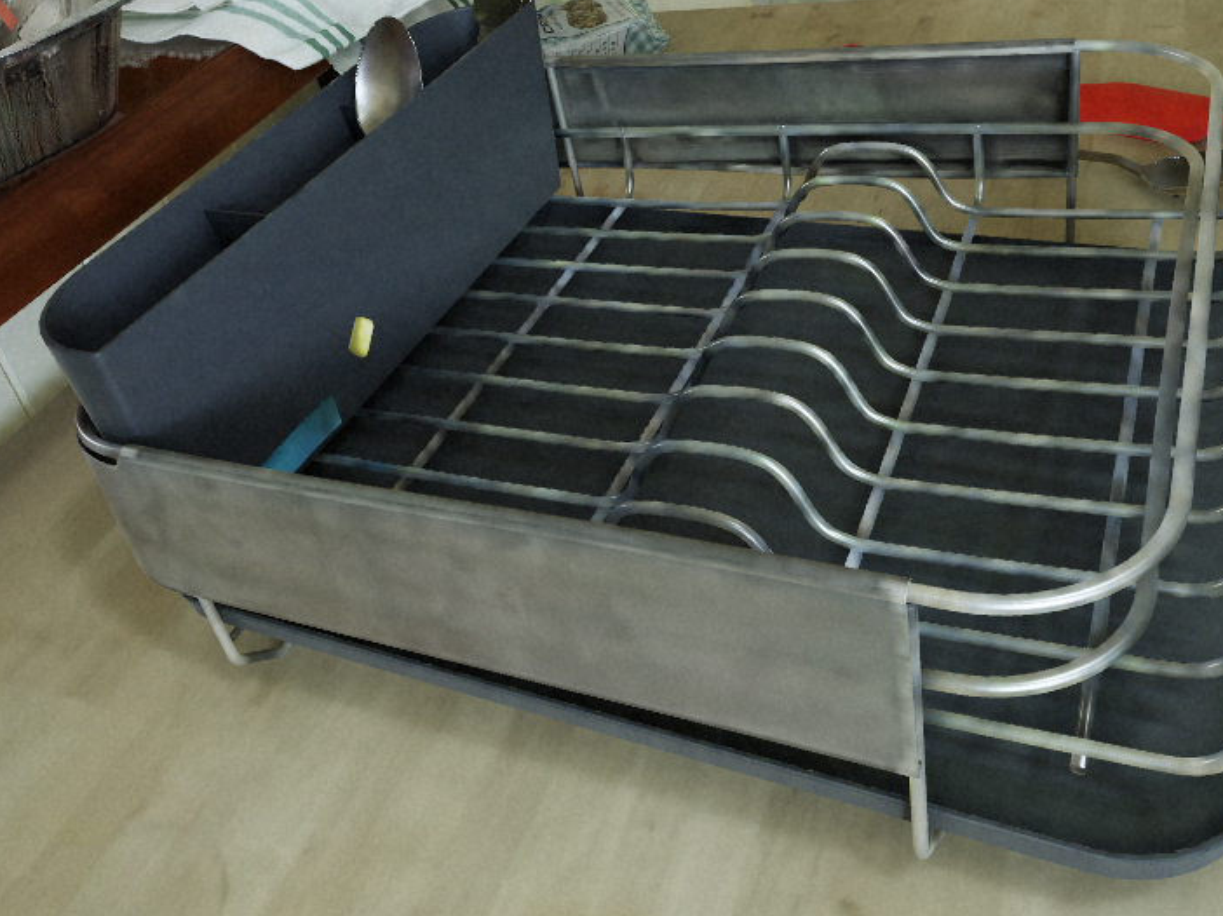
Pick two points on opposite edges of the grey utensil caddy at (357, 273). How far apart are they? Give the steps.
True size: about 11.2 cm
Opposite edges: (256, 136), (413, 348)
Size in pixels = sqrt((413 - 256)^2 + (348 - 136)^2) = 264 px
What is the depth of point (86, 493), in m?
0.590
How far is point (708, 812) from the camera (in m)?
0.376
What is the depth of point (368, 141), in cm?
48.4
